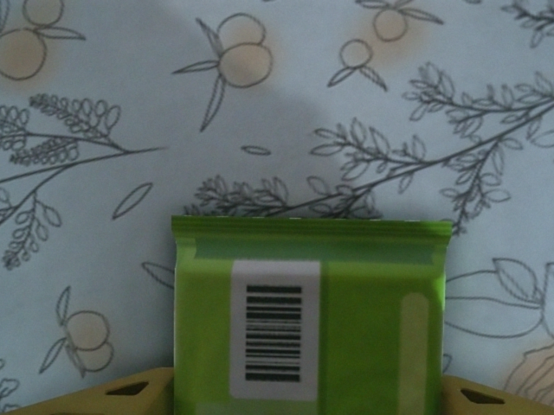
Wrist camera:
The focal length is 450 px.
What's the camera's distance to the point at (56, 121) (millimeters)? -> 98 mm
Give me the depth of the point at (405, 311). (in millimeters) -> 76 mm
Report the point-to-point distance between the point at (56, 121) and the point at (418, 370). (in millimeters) -> 87 mm
Guess how far the point at (418, 370) is from the lens. (in millimeters) -> 76 mm
Give me the range from the camera to the point at (226, 118). (in millimeters) -> 95 mm
Checking: how far is the point at (427, 399) from my camera right now (millimeters)? -> 76 mm
